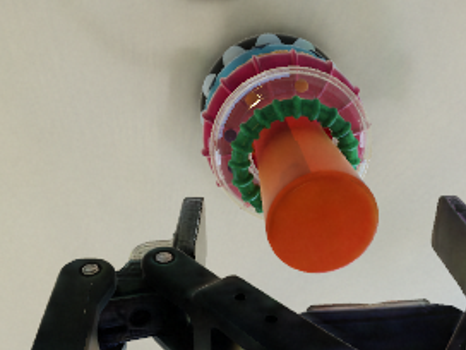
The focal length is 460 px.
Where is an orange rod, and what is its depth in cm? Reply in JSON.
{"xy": [340, 225], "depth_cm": 15.6}
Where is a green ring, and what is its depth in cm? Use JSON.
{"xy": [331, 115], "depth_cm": 20.2}
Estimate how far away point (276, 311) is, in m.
0.088
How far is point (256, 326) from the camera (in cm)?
8.3
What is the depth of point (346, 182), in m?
0.150
